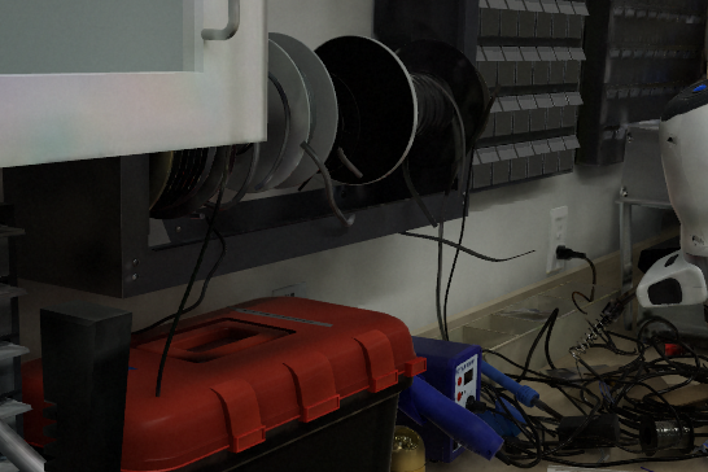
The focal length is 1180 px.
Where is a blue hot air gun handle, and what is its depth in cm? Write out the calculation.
Pixel: (476, 431)
Opposite edges: (412, 390), (509, 459)
Apparent size = √((509 - 412)² + (459 - 390)²) = 119 px
Real size ≈ 14.3 cm
Depth = focal length × real size / apparent size = 1180 × 14.3 / 119 = 141.8 cm
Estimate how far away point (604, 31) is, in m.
2.25
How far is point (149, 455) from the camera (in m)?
0.99
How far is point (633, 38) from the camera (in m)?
2.36
